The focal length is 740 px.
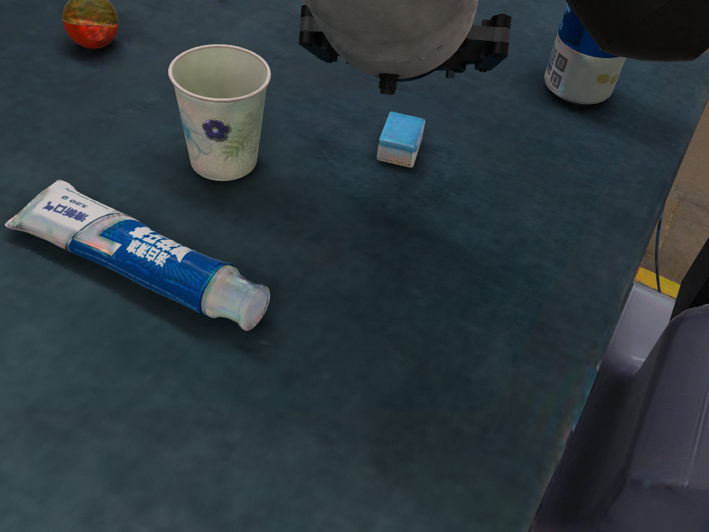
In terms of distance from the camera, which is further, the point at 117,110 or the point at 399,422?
the point at 117,110

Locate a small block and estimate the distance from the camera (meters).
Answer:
[403,128], 0.615 meters

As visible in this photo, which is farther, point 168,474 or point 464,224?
point 464,224

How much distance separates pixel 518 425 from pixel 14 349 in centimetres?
31.6

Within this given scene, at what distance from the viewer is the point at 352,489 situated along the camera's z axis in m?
0.417

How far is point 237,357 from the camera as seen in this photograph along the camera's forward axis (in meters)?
0.472

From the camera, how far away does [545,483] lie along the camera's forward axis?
0.432m

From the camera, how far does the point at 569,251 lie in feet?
1.851

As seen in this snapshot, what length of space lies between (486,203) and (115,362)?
30.8 cm

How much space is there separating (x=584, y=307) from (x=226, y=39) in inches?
17.04

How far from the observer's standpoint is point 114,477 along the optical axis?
1.344 feet

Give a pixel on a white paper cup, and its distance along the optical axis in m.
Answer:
[233, 103], 0.524 m

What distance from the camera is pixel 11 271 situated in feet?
1.652

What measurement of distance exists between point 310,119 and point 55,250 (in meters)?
0.245

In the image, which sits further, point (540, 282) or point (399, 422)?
point (540, 282)

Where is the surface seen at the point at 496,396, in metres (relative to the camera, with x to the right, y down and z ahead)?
(0.090, 0.083, 0.468)

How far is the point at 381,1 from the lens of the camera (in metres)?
0.269

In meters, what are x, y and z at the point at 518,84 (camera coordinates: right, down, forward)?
(0.159, -0.175, 0.717)

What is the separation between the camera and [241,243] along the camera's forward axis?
54.0 cm
